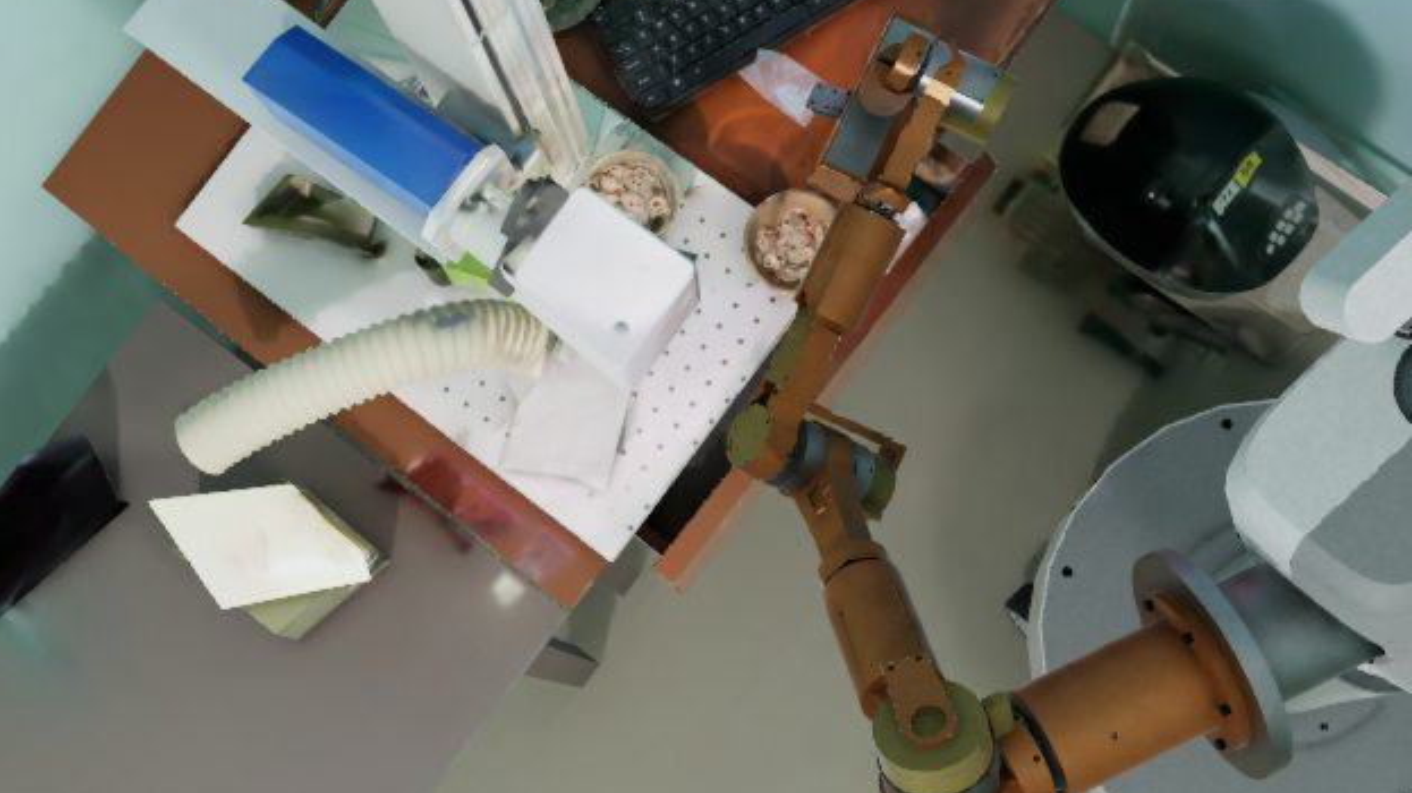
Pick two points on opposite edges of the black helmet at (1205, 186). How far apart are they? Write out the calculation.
Physical size ~ 24.1 cm
Edge pixels: (1144, 279), (1260, 104)
Apparent size = sqrt((1260 - 1144)**2 + (279 - 104)**2) = 210 px
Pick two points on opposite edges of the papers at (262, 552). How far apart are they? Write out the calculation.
Physical size ~ 10.6 cm
Edge pixels: (250, 489), (271, 598)
Apparent size = sqrt((271 - 250)**2 + (598 - 489)**2) = 111 px
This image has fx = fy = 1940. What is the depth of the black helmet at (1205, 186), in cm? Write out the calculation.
Depth = focal length * physical size / apparent size = 1940 * 24.1 / 210 = 222.6 cm
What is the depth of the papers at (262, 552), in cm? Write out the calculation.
Depth = focal length * physical size / apparent size = 1940 * 10.6 / 111 = 185.3 cm
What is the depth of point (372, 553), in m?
1.83
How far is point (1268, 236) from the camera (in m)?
2.22
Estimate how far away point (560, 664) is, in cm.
230.2
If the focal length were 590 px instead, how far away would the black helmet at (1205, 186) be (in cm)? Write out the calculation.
Depth = focal length * physical size / apparent size = 590 * 24.1 / 210 = 67.7 cm
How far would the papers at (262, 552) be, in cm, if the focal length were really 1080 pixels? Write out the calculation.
Depth = focal length * physical size / apparent size = 1080 * 10.6 / 111 = 103.1 cm
